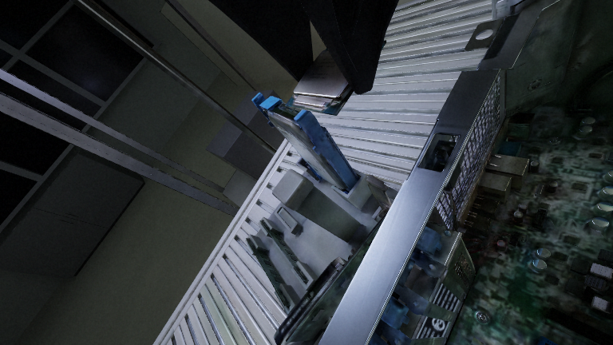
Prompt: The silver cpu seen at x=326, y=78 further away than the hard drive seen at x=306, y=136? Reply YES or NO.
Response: NO

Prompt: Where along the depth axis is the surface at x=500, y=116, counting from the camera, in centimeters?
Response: 19.5 cm

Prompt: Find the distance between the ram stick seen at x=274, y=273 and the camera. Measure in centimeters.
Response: 31.3 cm

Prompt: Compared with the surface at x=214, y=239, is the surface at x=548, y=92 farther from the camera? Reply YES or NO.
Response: NO

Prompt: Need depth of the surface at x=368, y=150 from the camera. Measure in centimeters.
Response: 36.3 cm

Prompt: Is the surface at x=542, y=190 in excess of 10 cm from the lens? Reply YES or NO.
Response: YES

